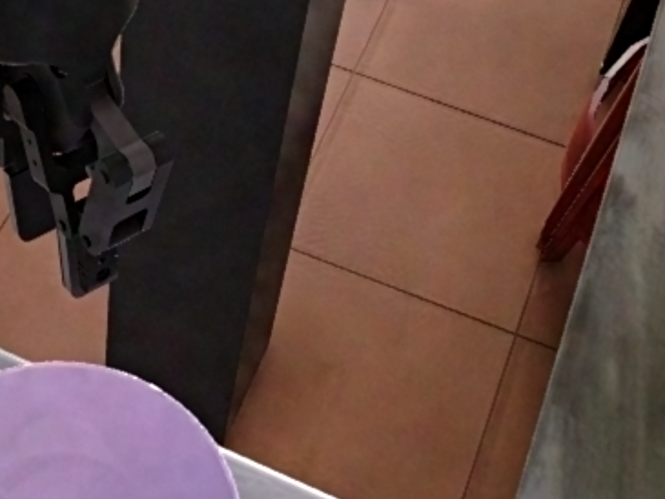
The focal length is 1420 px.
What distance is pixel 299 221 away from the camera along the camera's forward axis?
5.635 ft

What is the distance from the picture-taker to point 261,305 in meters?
1.389

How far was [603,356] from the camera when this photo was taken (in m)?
0.757

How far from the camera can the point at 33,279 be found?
161.3 centimetres

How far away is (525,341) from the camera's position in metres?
1.670

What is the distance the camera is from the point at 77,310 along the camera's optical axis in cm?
159.9

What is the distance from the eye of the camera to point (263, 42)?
1.028 m

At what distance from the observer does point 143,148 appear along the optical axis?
0.470 meters

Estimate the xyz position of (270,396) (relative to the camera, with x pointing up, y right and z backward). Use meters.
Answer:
(-0.161, -0.069, -1.577)

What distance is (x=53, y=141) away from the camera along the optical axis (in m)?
0.496

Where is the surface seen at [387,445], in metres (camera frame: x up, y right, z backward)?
(-0.210, 0.057, -1.566)

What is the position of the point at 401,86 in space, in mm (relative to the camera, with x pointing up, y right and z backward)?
(213, 89, -1866)
